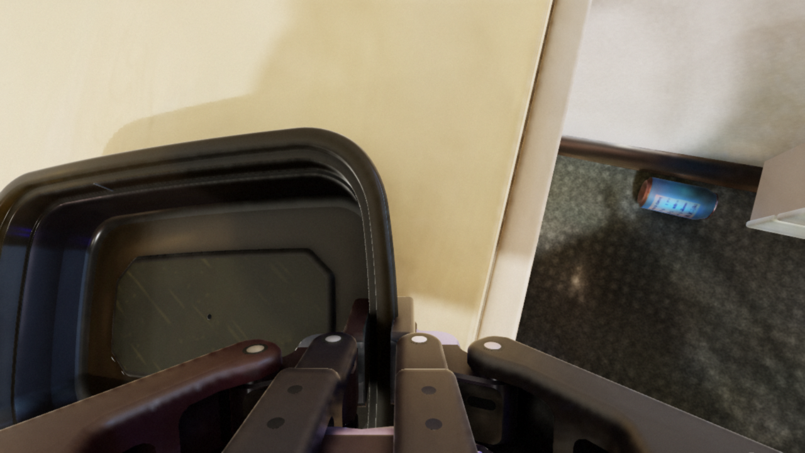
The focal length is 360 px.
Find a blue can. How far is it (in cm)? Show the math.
Position in the image: (689, 197)
Edges: (674, 215), (681, 183)
Size in pixels = √((681 - 674)² + (215 - 183)²) = 33 px
True size ≈ 6.5 cm
Distance = focal length × true size / size in pixels = 360 × 6.5 / 33 = 70.9 cm
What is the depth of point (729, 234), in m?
0.733
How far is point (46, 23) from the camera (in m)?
0.295
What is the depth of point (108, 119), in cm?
25.7
